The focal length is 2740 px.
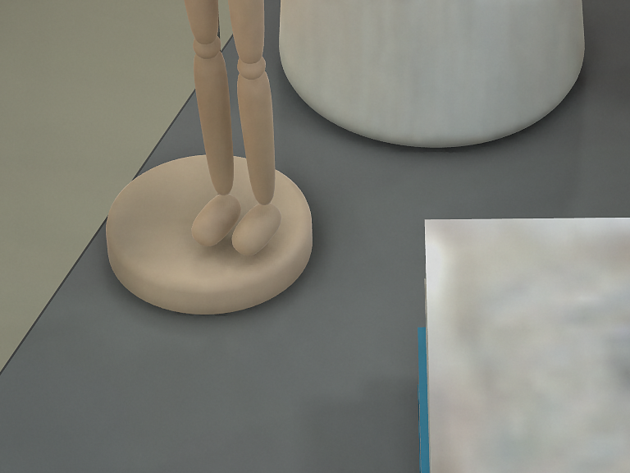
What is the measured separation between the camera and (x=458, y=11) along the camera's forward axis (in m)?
1.045

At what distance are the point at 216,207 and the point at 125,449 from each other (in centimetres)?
10.3

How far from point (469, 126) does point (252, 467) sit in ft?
0.623

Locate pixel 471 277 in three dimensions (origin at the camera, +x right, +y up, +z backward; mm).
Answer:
(52, -13, -906)

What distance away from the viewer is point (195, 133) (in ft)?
3.603

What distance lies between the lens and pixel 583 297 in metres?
0.898

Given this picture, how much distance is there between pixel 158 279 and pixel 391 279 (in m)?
0.088

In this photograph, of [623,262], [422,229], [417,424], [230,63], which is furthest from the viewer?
[230,63]

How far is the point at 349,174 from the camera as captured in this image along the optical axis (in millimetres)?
1077

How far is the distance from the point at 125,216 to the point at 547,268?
7.80 inches

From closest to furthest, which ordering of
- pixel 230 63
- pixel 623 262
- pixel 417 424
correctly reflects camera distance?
pixel 623 262, pixel 417 424, pixel 230 63

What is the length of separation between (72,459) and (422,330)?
0.430ft

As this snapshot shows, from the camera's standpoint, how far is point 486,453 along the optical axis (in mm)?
846

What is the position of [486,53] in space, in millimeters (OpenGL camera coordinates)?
(66, 71, -1059)

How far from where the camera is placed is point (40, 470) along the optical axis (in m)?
0.961

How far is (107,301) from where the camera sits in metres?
1.025

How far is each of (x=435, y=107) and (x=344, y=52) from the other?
0.136 ft

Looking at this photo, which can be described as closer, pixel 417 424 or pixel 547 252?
pixel 547 252

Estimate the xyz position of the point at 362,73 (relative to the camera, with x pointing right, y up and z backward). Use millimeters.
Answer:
(18, 64, -1070)

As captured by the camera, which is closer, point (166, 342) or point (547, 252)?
point (547, 252)

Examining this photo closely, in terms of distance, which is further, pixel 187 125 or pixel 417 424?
pixel 187 125

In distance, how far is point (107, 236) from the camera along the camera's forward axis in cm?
103.3

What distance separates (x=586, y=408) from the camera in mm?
859
